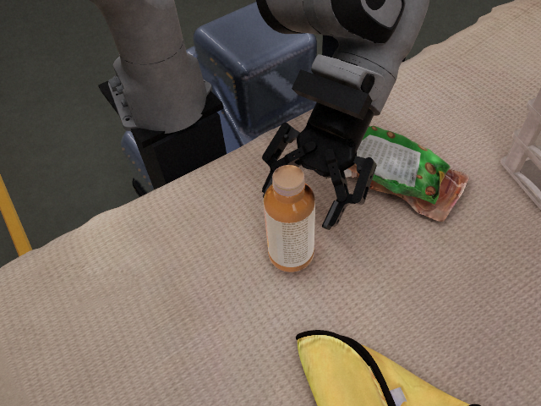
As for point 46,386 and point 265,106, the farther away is point 265,106.
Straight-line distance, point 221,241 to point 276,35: 49.3 centimeters.
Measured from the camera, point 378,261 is 71.5 centimeters away.
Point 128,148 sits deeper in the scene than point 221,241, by 64.6 centimeters.
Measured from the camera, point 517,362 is 61.7 centimeters away.
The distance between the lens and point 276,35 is 102.0 centimeters.
